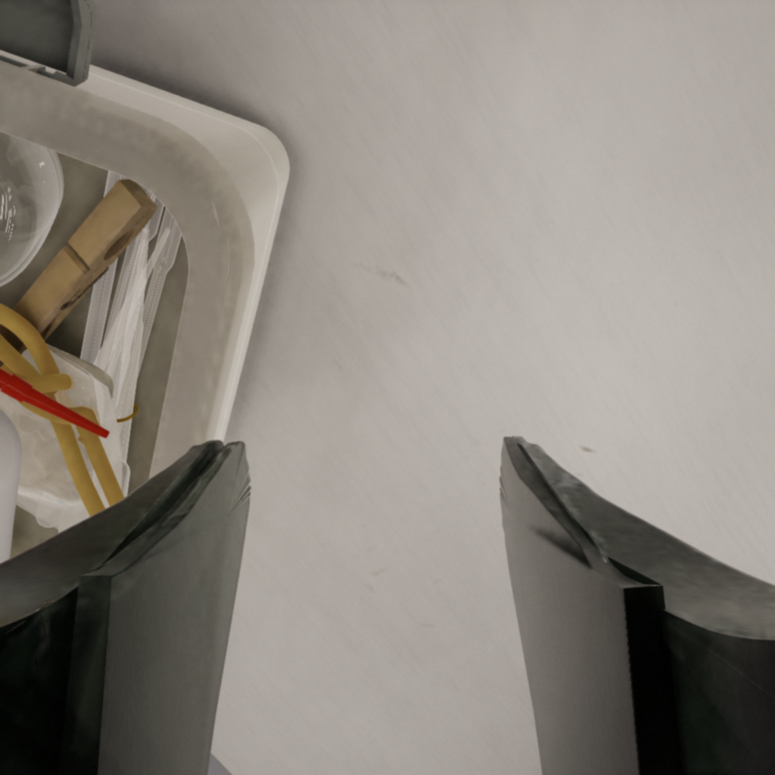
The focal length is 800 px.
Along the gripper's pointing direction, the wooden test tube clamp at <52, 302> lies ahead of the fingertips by 140 mm.
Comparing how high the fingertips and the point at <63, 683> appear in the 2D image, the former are higher.
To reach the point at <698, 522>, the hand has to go right.
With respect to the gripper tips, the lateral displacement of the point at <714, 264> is 133 mm to the right.
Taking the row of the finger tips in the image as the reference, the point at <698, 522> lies below it.
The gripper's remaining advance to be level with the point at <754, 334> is 128 mm.
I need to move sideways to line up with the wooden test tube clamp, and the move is 131 mm to the left.
